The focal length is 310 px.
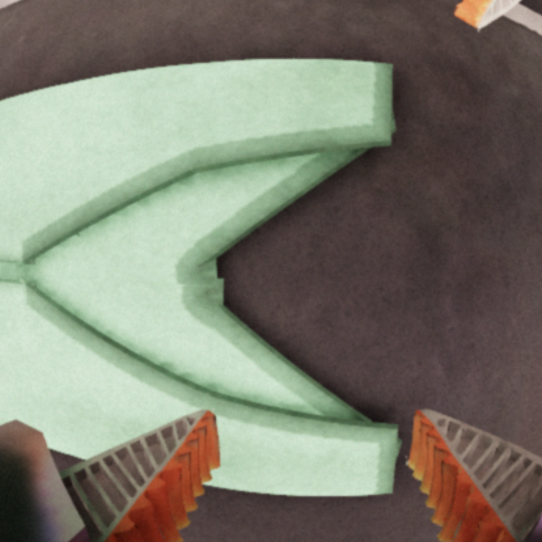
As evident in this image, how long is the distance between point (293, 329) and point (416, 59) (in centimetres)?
12.5

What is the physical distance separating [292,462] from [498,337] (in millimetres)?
99

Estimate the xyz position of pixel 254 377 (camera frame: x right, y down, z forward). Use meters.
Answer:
(-0.006, 0.037, 0.104)

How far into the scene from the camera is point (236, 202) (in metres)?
0.102

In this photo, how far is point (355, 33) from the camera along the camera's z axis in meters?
0.104

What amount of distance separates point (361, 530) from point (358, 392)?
83mm

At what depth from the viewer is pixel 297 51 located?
0.104 meters

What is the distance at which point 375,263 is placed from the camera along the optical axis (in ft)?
0.354

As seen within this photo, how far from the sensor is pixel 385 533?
11.3 centimetres

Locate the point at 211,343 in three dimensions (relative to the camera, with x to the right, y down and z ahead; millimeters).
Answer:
(-20, 25, 104)

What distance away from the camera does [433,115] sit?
105 mm

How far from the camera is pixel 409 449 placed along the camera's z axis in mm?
111

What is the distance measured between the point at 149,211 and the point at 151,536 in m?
0.093

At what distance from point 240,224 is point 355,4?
0.380 feet

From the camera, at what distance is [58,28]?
0.338 feet

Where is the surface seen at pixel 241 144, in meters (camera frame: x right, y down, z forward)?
(-0.010, -0.041, 0.096)

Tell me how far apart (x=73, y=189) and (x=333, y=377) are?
116 millimetres

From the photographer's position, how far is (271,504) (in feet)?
0.367
